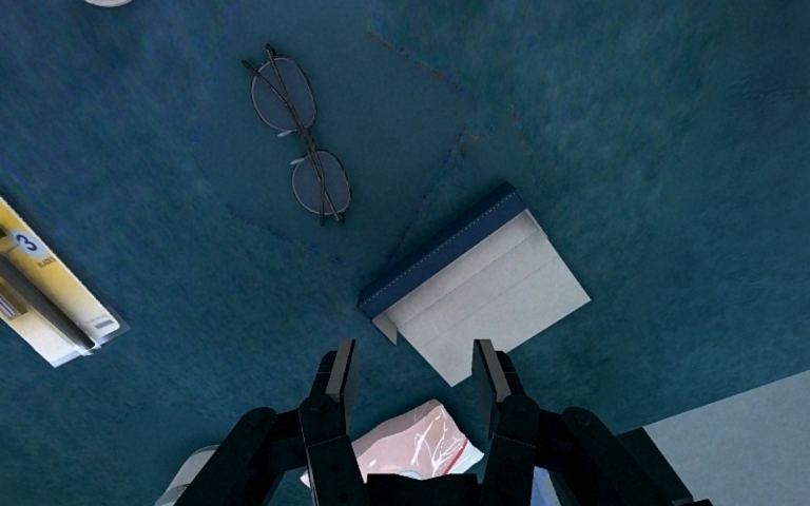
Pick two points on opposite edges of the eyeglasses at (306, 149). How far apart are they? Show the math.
Actual span ≈ 12.7 cm
Edges: (266, 60), (341, 224)
Span in the image = sqrt((341 - 266)^2 + (224 - 60)^2) = 180 px
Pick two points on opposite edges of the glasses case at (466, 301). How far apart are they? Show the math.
Actual span ≈ 15.6 cm
Edges: (410, 344), (552, 238)
Span in the image = sqrt((552 - 410)^2 + (344 - 238)^2) = 177 px
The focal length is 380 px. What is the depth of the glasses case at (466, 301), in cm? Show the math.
Distance from the camera = focal length * actual span / span in the image = 380 * 15.6 / 177 = 33.5 cm
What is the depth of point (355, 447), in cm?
38.4
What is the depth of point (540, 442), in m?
0.126
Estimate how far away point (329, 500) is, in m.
0.094
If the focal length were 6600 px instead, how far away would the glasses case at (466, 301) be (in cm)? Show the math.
Distance from the camera = focal length * actual span / span in the image = 6600 * 15.6 / 177 = 581.7 cm
